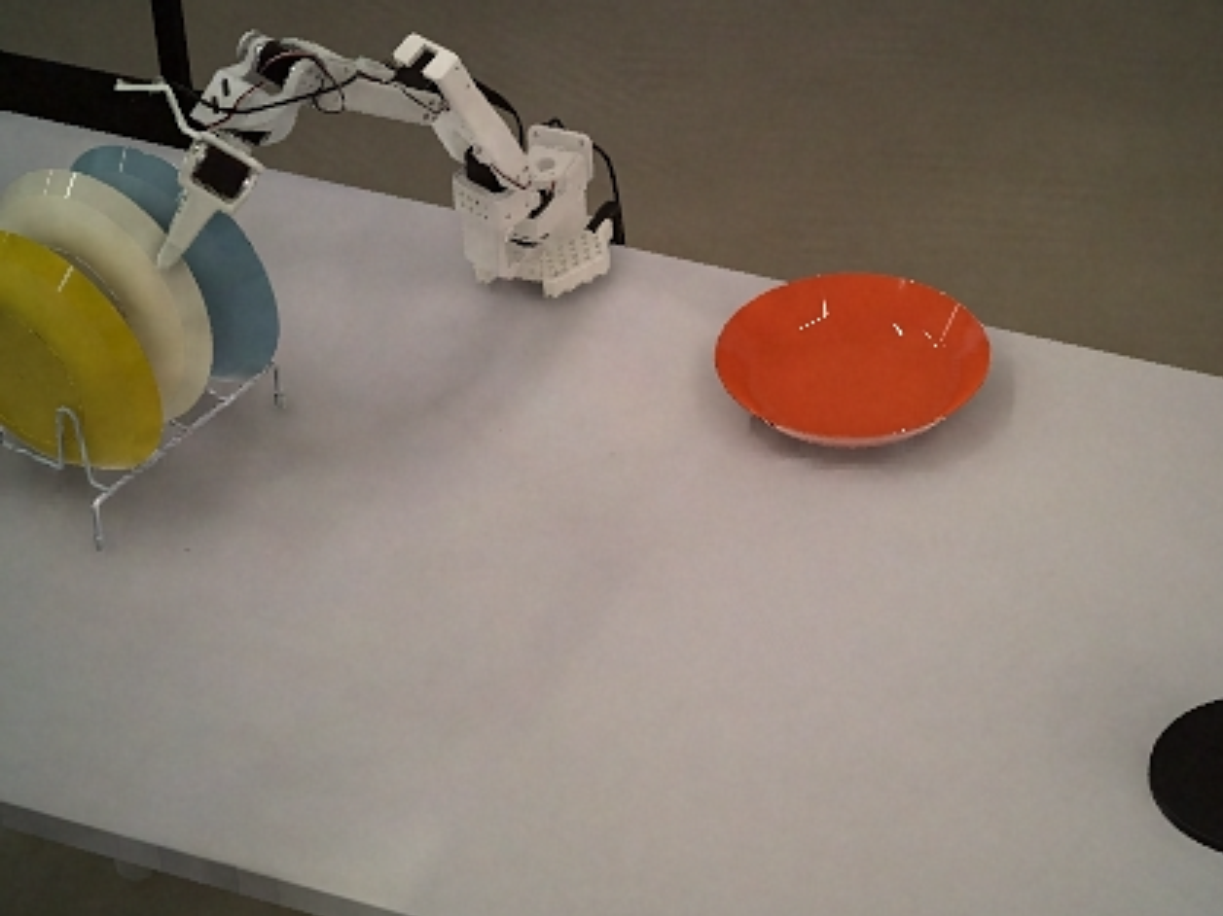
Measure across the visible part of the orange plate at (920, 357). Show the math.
Actual span: about 19.8 cm
Opposite edges: (715, 360), (989, 360)
Apparent span = 989 - 715 = 274 px
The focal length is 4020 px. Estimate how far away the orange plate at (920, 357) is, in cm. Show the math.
Distance from the camera = focal length * actual span / apparent span = 4020 * 19.8 / 274 = 290.5 cm
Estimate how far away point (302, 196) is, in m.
3.136
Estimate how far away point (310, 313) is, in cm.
301.4
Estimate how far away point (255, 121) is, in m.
2.717
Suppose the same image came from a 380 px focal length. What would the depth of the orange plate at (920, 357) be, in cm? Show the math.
Distance from the camera = focal length * actual span / apparent span = 380 * 19.8 / 274 = 27.5 cm
